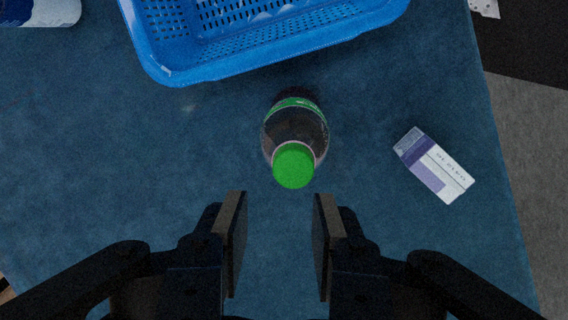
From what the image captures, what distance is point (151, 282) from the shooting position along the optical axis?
0.106 metres

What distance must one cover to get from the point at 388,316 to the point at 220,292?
0.108 feet

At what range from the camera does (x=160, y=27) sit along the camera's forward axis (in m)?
0.427

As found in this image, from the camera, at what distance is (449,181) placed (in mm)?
453

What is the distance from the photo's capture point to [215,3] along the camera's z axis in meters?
0.484

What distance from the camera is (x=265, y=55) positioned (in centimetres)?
40.1

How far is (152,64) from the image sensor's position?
407 millimetres

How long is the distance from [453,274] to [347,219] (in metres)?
0.045

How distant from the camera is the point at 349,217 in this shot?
143mm

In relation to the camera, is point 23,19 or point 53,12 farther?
point 53,12

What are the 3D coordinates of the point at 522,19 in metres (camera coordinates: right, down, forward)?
(0.320, -0.188, 0.572)

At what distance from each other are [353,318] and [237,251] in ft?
0.202

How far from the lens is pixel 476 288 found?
9.7 cm

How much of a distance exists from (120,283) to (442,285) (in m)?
0.076

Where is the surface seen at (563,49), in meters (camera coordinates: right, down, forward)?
(0.328, -0.130, 0.501)

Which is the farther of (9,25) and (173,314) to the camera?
(9,25)

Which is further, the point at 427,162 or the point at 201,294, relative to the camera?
the point at 427,162
